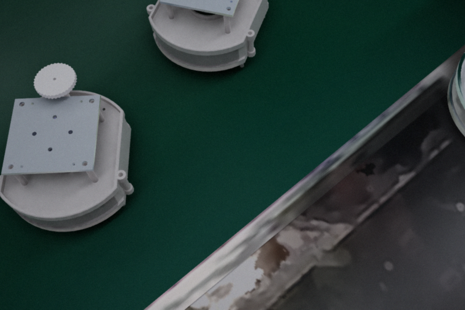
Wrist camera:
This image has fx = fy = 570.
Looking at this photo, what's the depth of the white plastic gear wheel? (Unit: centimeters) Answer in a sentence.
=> The white plastic gear wheel lies at roughly 27.4 centimeters from the camera.
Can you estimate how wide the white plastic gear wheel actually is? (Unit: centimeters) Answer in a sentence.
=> The real-world width of the white plastic gear wheel is close to 2.0 centimeters.
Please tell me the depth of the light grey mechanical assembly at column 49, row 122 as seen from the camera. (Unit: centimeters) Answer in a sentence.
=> In this image, the depth of the light grey mechanical assembly at column 49, row 122 is roughly 27.3 centimeters.
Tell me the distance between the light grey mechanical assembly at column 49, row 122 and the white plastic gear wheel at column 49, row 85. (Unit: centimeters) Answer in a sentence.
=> Between the light grey mechanical assembly at column 49, row 122 and the white plastic gear wheel at column 49, row 85, the distance is 1.8 centimeters.
